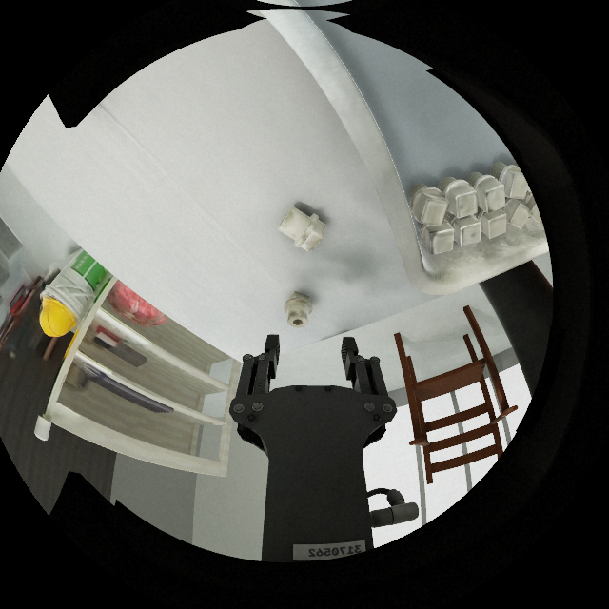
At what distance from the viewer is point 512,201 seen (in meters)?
0.108

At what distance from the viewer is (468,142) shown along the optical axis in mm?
99

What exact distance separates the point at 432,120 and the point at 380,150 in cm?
6.9

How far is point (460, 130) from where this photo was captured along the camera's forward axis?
0.311ft

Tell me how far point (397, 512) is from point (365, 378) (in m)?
0.083

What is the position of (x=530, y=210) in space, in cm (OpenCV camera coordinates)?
(17.3, -7.2, 10.3)

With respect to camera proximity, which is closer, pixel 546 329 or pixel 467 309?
pixel 546 329

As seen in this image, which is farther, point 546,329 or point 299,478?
point 546,329

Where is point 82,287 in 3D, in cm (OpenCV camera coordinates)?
(-107.0, -8.0, 72.8)

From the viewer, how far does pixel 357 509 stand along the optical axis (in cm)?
6.4

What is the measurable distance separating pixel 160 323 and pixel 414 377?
5.573 ft

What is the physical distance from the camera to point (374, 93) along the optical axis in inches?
3.39

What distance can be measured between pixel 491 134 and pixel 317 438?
0.222 meters

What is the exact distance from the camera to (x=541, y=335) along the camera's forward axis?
20.4cm

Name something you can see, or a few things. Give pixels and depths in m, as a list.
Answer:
- yellow helmet [49,314]: 0.591 m
- wooden armchair [467,378]: 1.102 m
- plastic plug [296,313]: 0.201 m

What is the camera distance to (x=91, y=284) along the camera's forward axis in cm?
80.3

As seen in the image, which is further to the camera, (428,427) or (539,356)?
(428,427)

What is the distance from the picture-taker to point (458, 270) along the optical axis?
144 millimetres
